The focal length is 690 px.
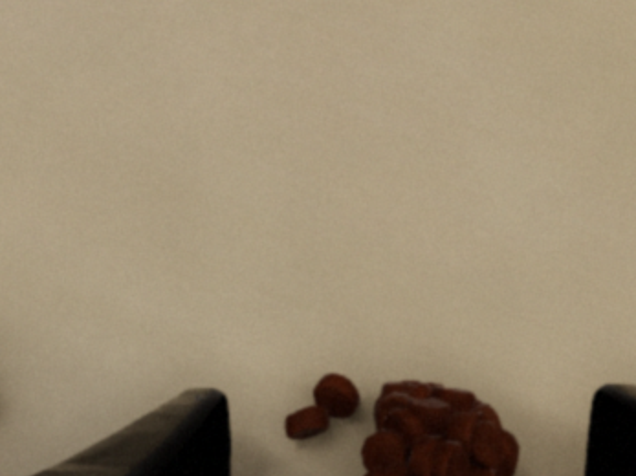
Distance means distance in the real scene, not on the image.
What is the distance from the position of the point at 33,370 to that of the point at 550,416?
96mm

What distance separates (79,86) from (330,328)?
3.41 inches

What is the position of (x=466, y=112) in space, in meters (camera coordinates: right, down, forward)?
(0.034, -0.029, 0.159)

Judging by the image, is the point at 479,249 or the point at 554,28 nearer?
the point at 479,249

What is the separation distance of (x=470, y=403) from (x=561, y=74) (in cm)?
9.5

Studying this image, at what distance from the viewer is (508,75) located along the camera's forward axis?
0.164 m

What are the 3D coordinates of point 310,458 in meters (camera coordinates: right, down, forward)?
(-0.001, 0.039, 0.120)

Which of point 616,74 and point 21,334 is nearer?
point 21,334

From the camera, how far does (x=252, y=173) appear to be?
154mm

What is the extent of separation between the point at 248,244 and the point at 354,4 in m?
0.074

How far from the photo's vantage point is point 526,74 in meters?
0.164

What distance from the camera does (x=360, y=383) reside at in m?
0.127

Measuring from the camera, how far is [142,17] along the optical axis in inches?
7.11

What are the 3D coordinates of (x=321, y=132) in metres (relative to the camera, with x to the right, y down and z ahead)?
(0.001, -0.023, 0.158)

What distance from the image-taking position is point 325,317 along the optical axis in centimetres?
13.4

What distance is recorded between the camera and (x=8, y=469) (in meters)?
0.123

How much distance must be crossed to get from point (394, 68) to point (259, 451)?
9.5 centimetres

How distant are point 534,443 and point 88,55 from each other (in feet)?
0.443

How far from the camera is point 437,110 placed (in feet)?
0.525

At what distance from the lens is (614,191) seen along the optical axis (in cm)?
14.6
